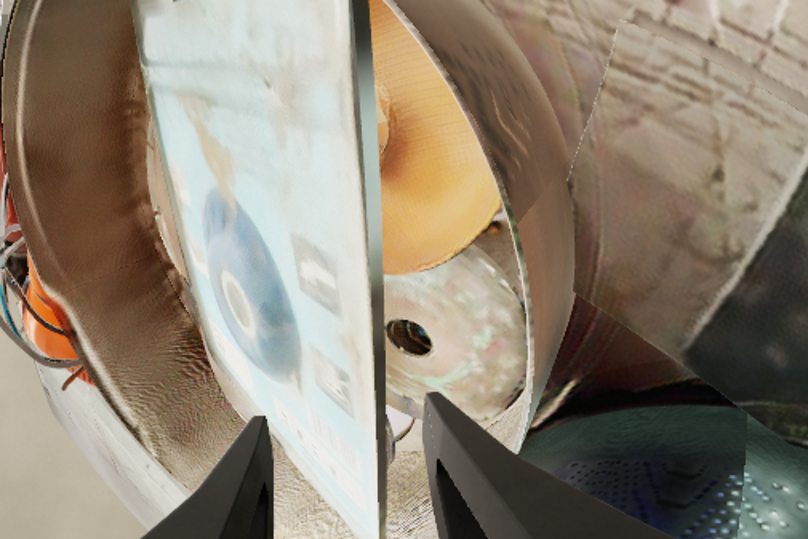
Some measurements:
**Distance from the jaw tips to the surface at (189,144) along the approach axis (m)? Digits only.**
0.101

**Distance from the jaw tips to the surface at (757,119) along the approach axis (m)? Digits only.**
0.020

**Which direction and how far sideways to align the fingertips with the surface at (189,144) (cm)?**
left by 5.1

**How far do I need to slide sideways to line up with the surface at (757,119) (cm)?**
right by 11.2

